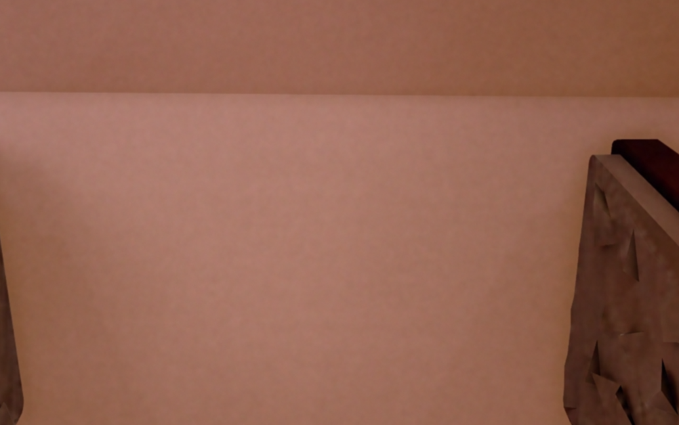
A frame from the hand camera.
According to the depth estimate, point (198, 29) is 6.5 cm from the camera.
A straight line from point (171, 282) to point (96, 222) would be 0.8 cm long.
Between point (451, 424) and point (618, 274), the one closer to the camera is point (618, 274).
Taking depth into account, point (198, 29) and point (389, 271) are 2.6 cm apart.
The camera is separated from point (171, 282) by 7.8 cm.
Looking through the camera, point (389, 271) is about 7.8 cm away.
